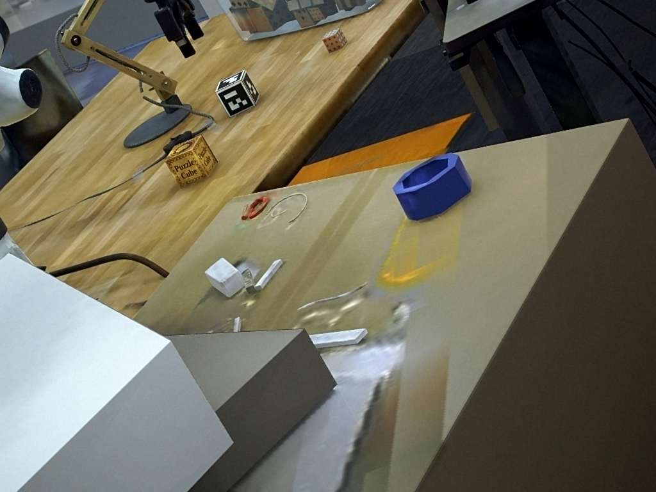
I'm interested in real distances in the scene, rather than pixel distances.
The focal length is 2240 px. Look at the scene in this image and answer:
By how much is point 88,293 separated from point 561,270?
1.064m

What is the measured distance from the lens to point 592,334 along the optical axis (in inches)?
110.64

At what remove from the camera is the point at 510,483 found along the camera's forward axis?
2.562m

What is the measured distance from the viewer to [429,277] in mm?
2905

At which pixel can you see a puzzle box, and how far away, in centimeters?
(191, 161), 383.5 centimeters

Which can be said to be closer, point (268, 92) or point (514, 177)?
point (514, 177)

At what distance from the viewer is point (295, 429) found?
2.693m

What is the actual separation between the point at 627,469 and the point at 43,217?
1.663 m

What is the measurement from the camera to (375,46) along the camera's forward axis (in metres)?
4.049

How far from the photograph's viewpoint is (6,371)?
104.13 inches

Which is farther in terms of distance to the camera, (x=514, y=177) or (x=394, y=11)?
(x=394, y=11)

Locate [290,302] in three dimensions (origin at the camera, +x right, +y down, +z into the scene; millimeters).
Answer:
(-51, 78, 3071)

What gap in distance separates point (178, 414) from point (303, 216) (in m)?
0.946

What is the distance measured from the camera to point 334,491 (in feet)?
8.179

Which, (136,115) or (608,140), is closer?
(608,140)

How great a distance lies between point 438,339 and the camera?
2716 mm

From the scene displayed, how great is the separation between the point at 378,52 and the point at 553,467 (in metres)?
1.541

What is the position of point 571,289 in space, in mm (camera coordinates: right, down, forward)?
(304, 55, 2795)
